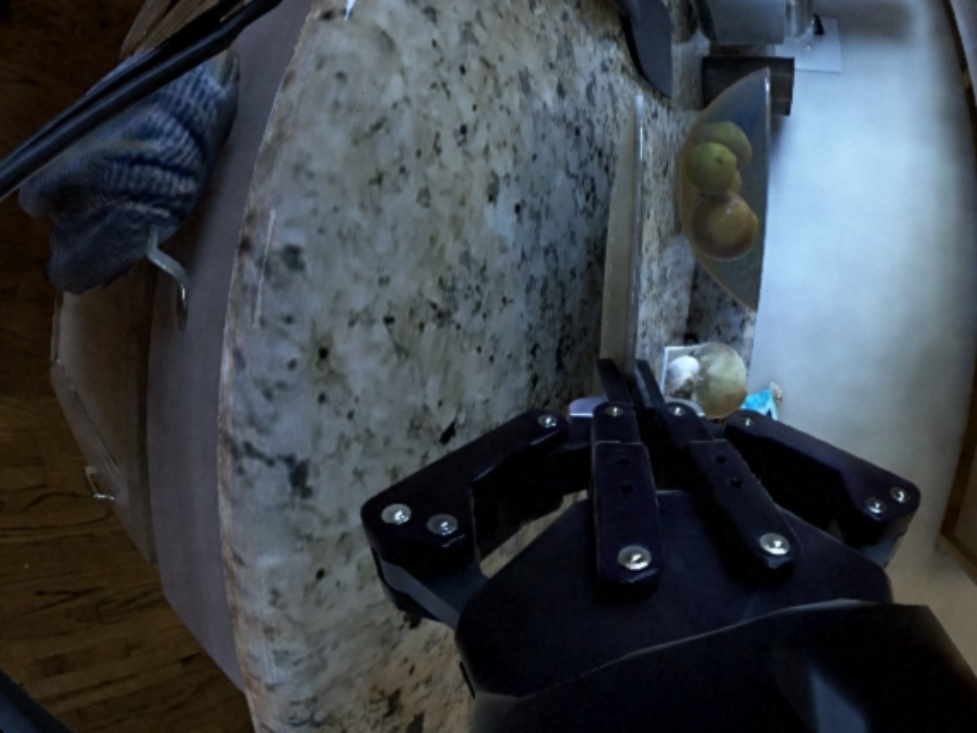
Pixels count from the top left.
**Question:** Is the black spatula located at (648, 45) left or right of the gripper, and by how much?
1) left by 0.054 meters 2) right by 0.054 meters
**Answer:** 2

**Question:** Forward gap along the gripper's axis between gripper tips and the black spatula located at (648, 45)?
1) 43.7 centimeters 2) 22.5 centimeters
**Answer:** 2

